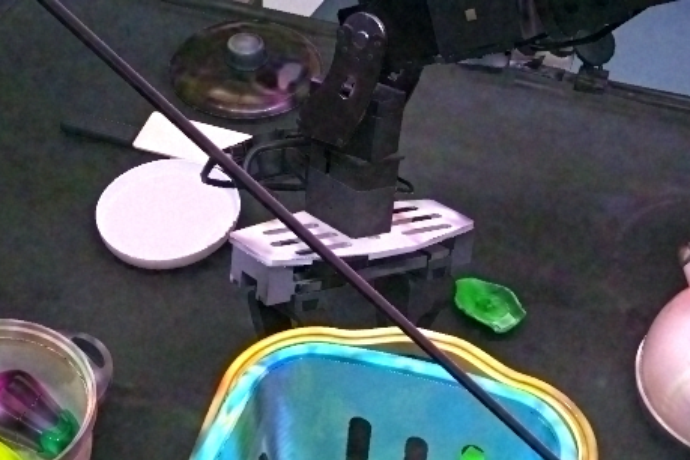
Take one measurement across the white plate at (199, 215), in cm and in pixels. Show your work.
Actual size ≈ 9.6 cm
Edge pixels: (96, 214), (239, 214)
Apparent size = 239 − 96 = 143 px
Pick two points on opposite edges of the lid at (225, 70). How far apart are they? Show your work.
Actual size ≈ 11.9 cm
Edge pixels: (168, 70), (324, 70)
Apparent size = 324 − 168 = 156 px
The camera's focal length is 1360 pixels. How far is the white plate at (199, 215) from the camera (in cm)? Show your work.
Distance = focal length × actual size ÷ apparent size = 1360 × 9.6 ÷ 143 = 91.3 cm
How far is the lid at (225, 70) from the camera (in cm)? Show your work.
Distance = focal length × actual size ÷ apparent size = 1360 × 11.9 ÷ 156 = 103.7 cm
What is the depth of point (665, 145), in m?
1.02
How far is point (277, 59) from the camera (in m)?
1.04
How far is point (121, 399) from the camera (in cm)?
84.1
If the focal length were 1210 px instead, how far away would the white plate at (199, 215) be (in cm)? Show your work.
Distance = focal length × actual size ÷ apparent size = 1210 × 9.6 ÷ 143 = 81.2 cm
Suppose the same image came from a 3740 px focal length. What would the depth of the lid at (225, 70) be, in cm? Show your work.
Distance = focal length × actual size ÷ apparent size = 3740 × 11.9 ÷ 156 = 285.3 cm
